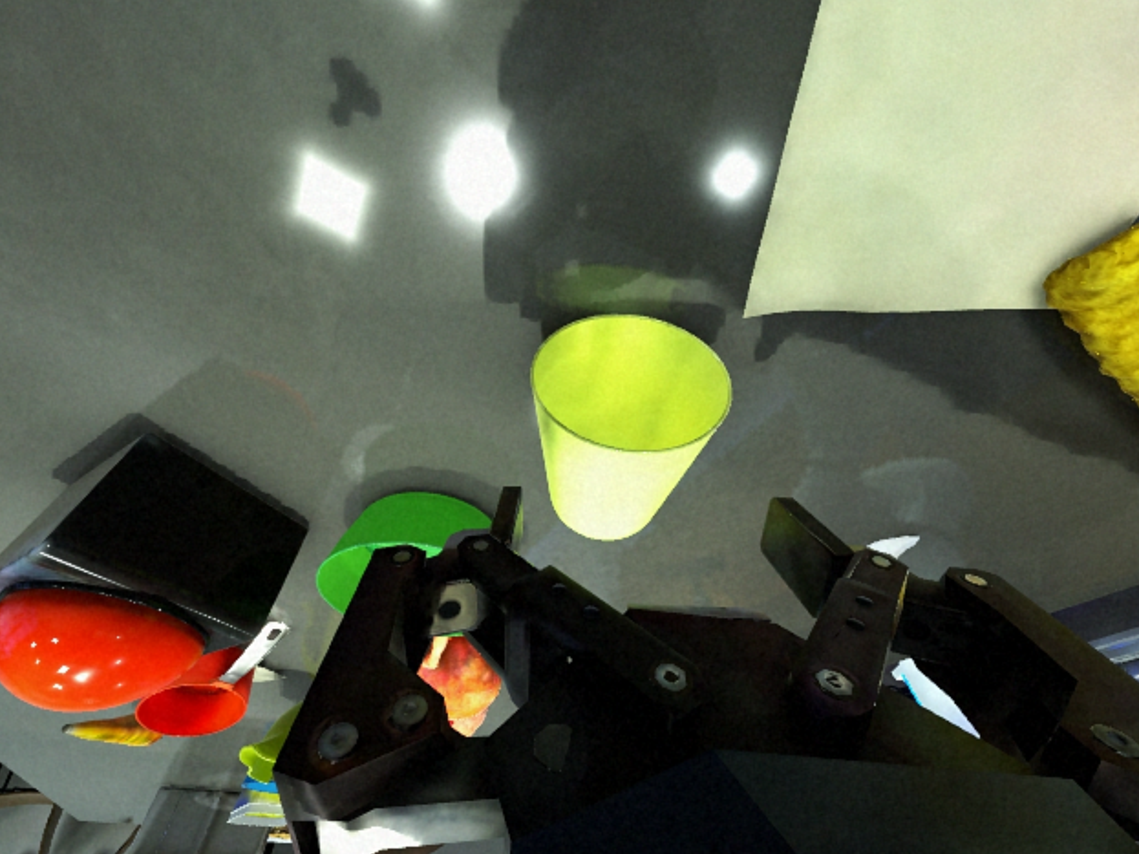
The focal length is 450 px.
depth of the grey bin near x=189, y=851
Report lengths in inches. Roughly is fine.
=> 40 in from the camera.
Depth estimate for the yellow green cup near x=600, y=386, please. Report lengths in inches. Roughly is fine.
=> It's roughly 9 in from the lens.
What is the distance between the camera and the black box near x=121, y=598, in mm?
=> I'd estimate 216 mm.
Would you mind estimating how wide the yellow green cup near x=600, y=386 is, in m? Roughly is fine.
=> Looks like 0.07 m.
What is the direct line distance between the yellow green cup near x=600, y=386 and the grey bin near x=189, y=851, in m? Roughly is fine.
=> Roughly 1.48 m in a straight line.
